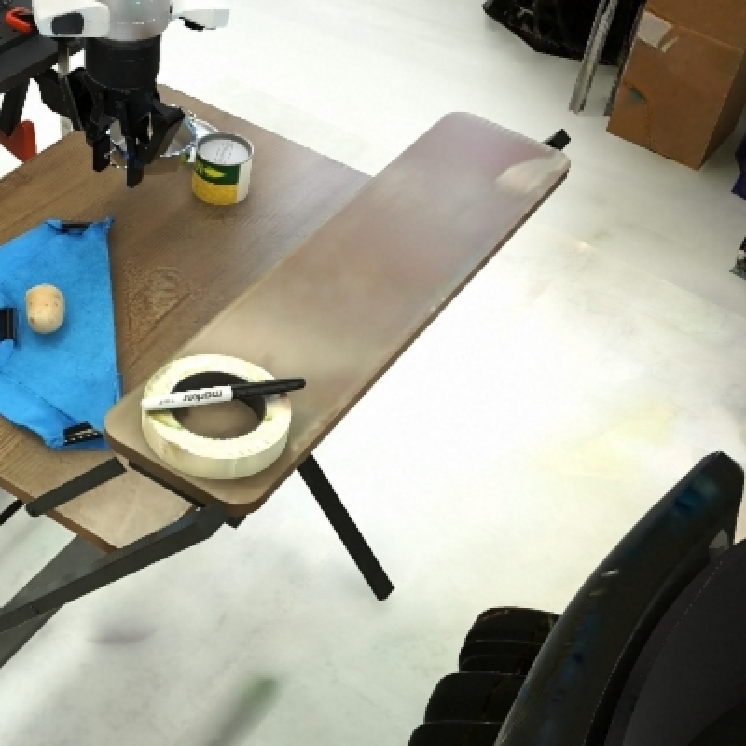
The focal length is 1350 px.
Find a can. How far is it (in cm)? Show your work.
Position in the image: (222, 187)
Edge pixels: (192, 177), (247, 183)
Apparent size = sqrt((247 - 192)^2 + (183 - 177)^2) = 55 px
True size ≈ 6.2 cm
Depth = focal length * true size / apparent size = 1350 * 6.2 / 55 = 152.2 cm
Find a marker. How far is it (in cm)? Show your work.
Position in the image: (187, 396)
Edge pixels: (141, 405), (230, 392)
Apparent size = sqrt((230 - 141)^2 + (405 - 392)^2) = 90 px
True size ≈ 7.1 cm
Depth = focal length * true size / apparent size = 1350 * 7.1 / 90 = 106.5 cm
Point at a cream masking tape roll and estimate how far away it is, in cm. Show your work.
Position in the image: (213, 457)
Edge pixels: (151, 448), (288, 431)
Apparent size = sqrt((288 - 151)^2 + (448 - 431)^2) = 138 px
True size ≈ 10.7 cm
Depth = focal length * true size / apparent size = 1350 * 10.7 / 138 = 104.7 cm
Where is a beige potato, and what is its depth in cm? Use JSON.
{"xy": [47, 312], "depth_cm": 129.4}
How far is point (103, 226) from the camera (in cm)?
142.9
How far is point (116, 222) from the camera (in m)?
1.47
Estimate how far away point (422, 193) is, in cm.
133.8
